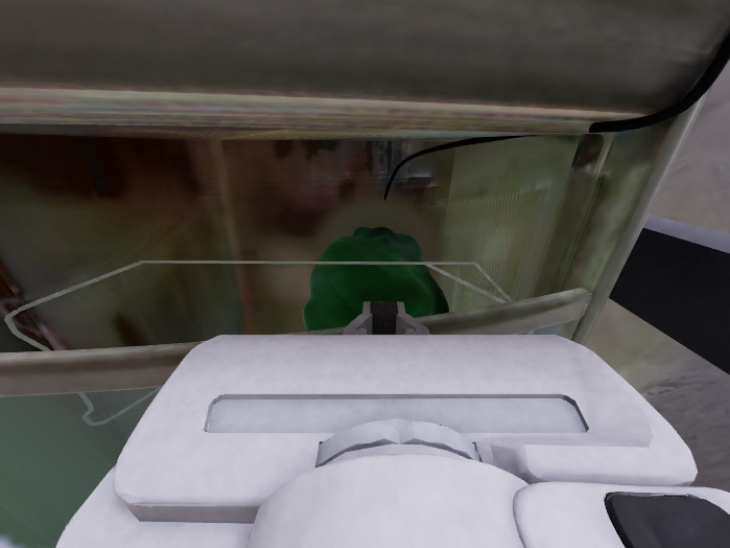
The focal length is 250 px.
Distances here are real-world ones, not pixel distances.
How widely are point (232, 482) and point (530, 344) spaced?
13.5 centimetres

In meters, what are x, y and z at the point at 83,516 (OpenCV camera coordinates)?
(-0.088, 0.076, 0.083)

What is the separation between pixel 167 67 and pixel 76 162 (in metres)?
0.415

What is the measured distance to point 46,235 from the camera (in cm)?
32.6

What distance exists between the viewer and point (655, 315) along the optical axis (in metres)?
0.407

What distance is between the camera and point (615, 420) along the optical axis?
0.289 feet

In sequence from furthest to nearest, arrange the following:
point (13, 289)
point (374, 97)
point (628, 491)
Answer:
point (13, 289)
point (374, 97)
point (628, 491)

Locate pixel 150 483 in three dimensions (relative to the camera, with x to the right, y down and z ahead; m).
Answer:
(-0.064, 0.063, 0.078)

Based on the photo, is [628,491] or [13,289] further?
[13,289]

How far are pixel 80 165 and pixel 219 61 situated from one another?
431 millimetres

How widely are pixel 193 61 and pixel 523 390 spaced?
0.185 meters

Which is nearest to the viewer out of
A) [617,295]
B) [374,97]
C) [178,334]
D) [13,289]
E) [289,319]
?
[374,97]

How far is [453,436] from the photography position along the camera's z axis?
0.079 meters

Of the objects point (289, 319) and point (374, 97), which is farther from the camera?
point (289, 319)

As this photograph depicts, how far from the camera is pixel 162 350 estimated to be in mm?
164

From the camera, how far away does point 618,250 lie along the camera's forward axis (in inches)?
8.05

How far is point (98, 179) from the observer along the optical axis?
1.268ft

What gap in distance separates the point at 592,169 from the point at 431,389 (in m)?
0.238

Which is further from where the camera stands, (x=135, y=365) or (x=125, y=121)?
(x=135, y=365)

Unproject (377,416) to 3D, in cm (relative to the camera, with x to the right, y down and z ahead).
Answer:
(0.5, 5.5, 9.8)

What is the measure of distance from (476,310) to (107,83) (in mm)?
237

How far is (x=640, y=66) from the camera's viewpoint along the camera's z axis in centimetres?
13.7

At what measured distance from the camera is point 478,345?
0.126 meters
